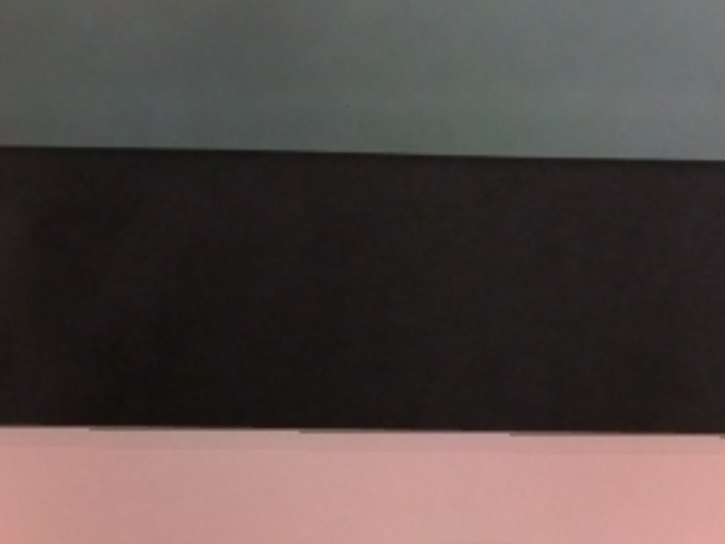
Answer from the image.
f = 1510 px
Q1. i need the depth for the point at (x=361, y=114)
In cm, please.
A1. 86.2 cm

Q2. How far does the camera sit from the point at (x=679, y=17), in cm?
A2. 75.8 cm

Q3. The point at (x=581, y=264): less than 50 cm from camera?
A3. yes

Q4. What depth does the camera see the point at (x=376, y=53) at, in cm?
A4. 79.9 cm

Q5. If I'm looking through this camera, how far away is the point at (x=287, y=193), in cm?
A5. 23.7 cm

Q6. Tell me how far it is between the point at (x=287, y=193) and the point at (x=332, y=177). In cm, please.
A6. 0.7 cm

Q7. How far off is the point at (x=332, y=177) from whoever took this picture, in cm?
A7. 23.8 cm

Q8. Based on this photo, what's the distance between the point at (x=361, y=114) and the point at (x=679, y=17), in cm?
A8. 19.4 cm

